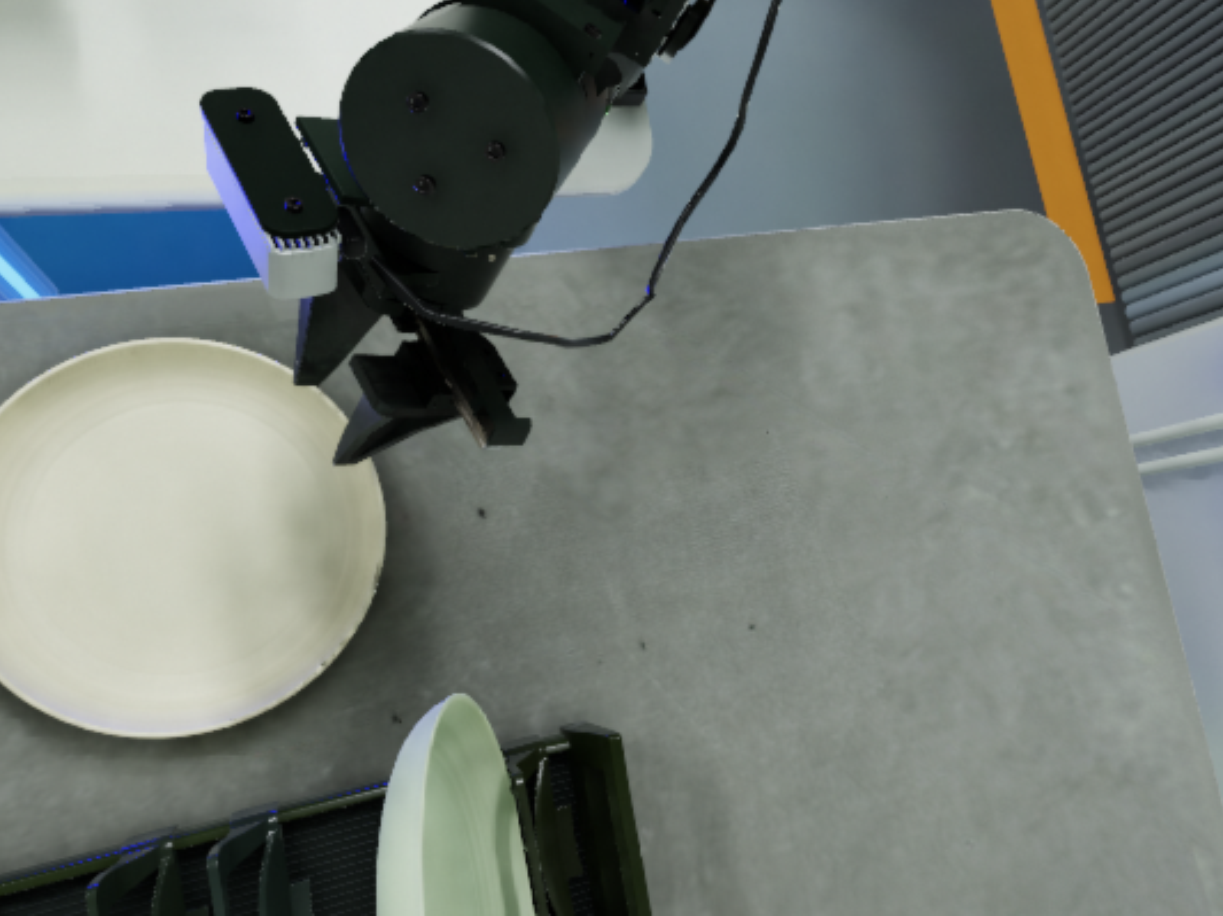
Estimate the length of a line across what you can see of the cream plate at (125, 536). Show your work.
True size ≈ 19.9 cm
Edge pixels: (167, 338), (167, 736)
Apparent size = 736 − 338 = 398 px
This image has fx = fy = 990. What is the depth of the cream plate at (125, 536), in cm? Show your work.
Distance = focal length × true size ÷ apparent size = 990 × 19.9 ÷ 398 = 49.5 cm
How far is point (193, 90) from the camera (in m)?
0.552
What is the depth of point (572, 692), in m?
0.570
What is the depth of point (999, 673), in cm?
66.9
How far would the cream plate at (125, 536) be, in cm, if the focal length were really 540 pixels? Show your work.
Distance = focal length × true size ÷ apparent size = 540 × 19.9 ÷ 398 = 27.0 cm
